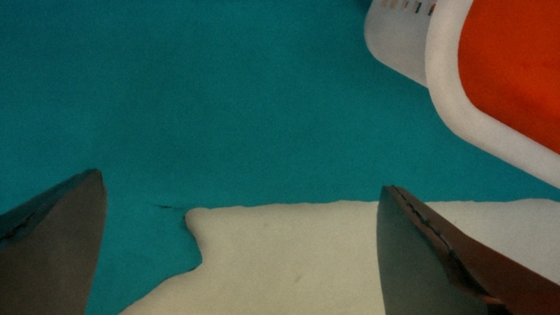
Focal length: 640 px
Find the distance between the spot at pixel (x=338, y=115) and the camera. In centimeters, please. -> Roughly 43.0 cm.
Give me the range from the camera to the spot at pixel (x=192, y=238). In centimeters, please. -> The spot at pixel (x=192, y=238) sits about 40.4 cm away.
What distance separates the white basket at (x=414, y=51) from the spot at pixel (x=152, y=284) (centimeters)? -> Around 22.3 cm.
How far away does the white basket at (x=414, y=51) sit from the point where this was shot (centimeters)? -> Somewhere near 28.3 cm.
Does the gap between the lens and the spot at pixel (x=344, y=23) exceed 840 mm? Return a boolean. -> false
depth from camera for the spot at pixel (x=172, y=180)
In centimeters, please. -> Close to 37.8 cm.
